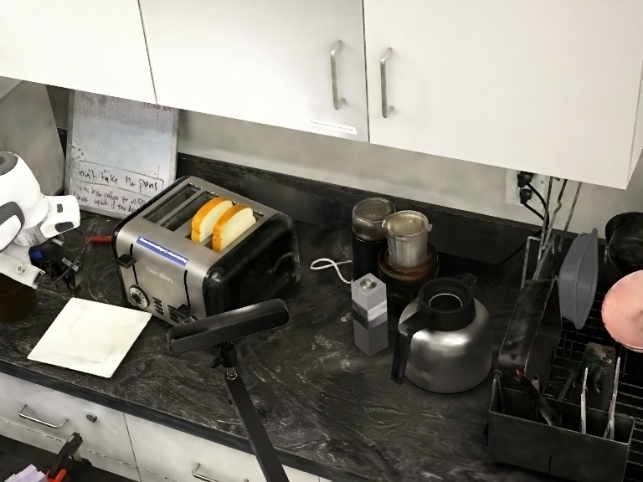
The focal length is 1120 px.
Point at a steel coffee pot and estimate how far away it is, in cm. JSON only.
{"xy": [429, 343], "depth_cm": 190.3}
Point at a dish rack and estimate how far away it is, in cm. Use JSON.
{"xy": [545, 270], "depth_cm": 199.8}
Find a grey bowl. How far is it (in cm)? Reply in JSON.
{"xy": [573, 290], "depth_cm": 188.2}
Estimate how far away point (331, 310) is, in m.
2.161
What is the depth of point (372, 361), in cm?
204.0
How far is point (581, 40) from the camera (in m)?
1.506
